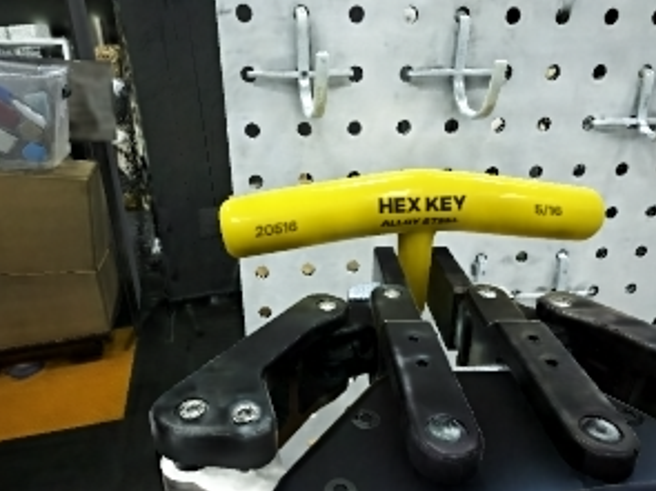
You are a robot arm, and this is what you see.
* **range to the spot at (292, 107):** 22.8 centimetres
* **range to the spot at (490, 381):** 9.7 centimetres
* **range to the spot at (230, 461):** 8.1 centimetres
